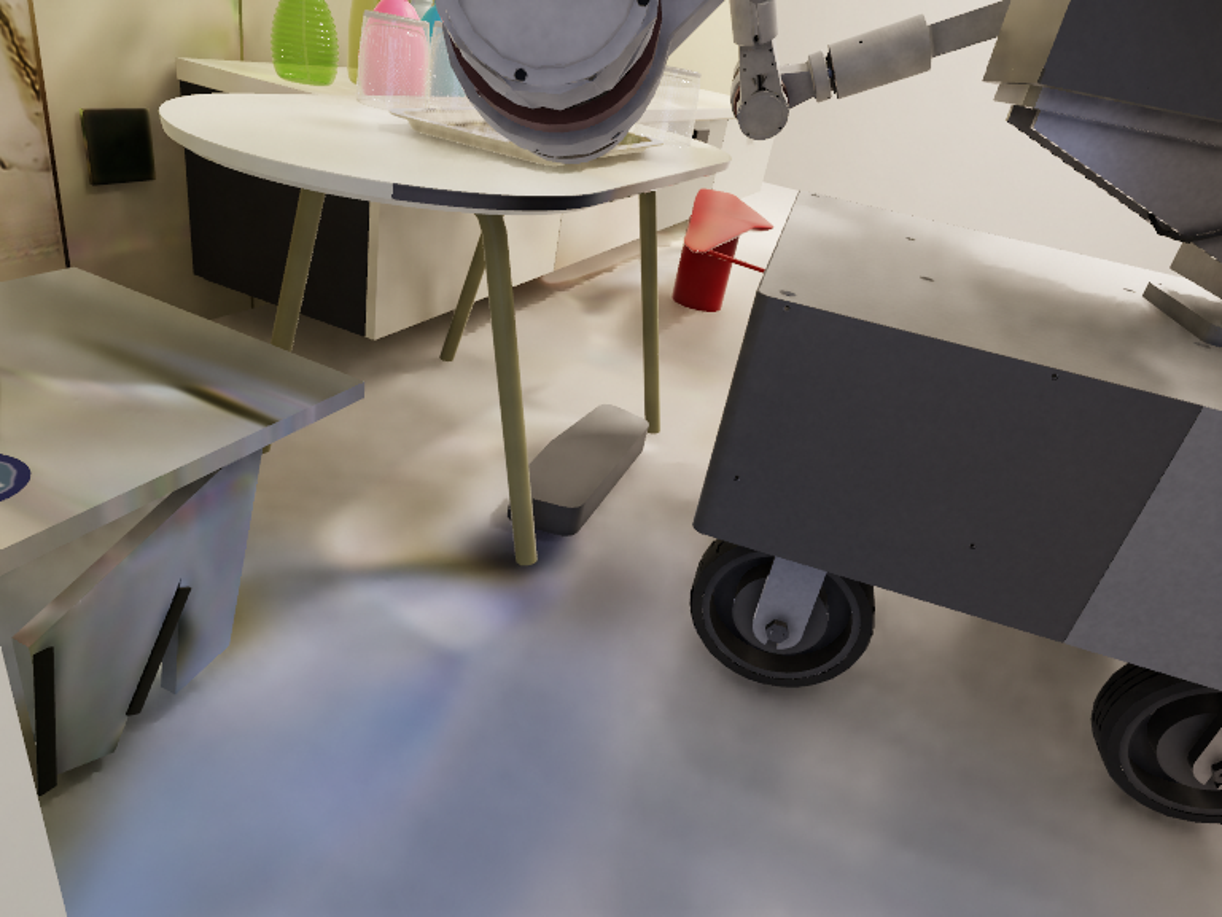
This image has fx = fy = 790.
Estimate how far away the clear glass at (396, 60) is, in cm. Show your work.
Real span ~ 7.4 cm
Opposite edges: (359, 58), (429, 63)
Apparent span = sqrt((429 - 359)**2 + (63 - 58)**2) = 70 px
Distance = focal length * real span / apparent span = 790 * 7.4 / 70 = 83.5 cm
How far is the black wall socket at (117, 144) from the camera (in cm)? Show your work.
Real span ~ 9.2 cm
Opposite edges: (114, 108), (121, 182)
Apparent span = sqrt((121 - 114)**2 + (182 - 108)**2) = 74 px
Distance = focal length * real span / apparent span = 790 * 9.2 / 74 = 98.2 cm
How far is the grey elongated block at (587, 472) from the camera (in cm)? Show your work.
Real span ~ 10.2 cm
Opposite edges: (550, 442), (610, 490)
Apparent span = sqrt((610 - 550)**2 + (490 - 442)**2) = 77 px
Distance = focal length * real span / apparent span = 790 * 10.2 / 77 = 104.6 cm
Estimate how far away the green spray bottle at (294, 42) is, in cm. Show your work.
Real span ~ 8.4 cm
Opposite edges: (270, 42), (336, 42)
Apparent span = 336 - 270 = 66 px
Distance = focal length * real span / apparent span = 790 * 8.4 / 66 = 100.5 cm
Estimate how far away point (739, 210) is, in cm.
185.5
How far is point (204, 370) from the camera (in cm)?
62.0
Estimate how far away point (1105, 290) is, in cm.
77.2
